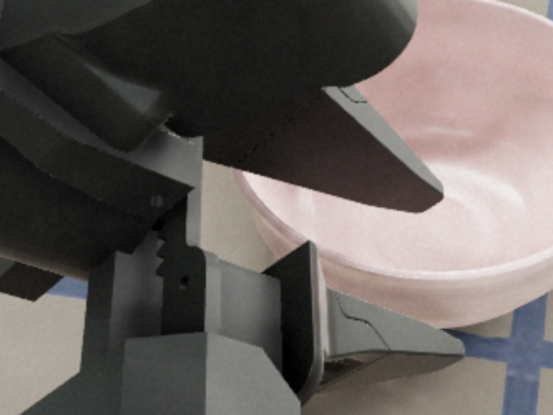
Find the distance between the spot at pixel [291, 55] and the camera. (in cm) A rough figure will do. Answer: 15 cm.
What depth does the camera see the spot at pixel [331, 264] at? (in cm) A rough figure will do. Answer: 26 cm.
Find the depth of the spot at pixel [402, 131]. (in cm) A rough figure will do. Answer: 34 cm.
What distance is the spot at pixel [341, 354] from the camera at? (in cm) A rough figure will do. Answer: 20 cm.
